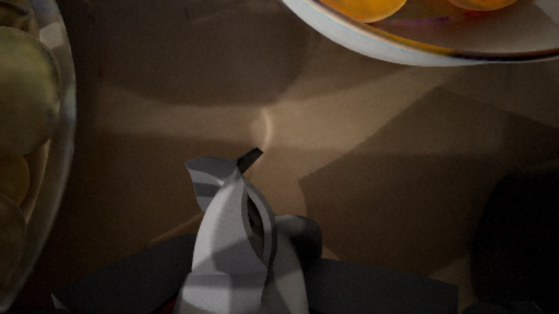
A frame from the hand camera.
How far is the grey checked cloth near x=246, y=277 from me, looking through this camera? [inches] I'd say 4 inches.
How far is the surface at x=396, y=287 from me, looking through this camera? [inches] I'd say 4 inches.
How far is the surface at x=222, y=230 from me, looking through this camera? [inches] I'd say 4 inches.
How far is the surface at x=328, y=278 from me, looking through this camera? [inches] I'd say 5 inches.
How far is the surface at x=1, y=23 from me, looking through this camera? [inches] I'd say 7 inches.
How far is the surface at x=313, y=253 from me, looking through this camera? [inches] I'd say 5 inches.
